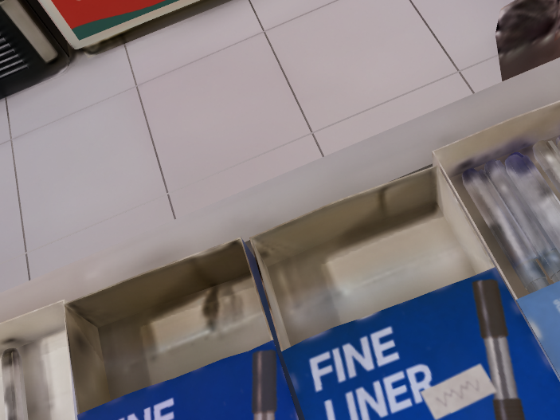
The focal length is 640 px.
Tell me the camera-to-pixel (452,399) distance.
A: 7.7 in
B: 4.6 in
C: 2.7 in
A
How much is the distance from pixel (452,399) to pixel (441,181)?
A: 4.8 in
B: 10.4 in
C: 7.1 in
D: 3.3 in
D
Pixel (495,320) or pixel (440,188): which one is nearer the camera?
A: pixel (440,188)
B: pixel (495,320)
B
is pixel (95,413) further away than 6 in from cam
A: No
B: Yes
B
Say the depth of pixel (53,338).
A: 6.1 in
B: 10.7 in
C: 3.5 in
B
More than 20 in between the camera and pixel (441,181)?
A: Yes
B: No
B
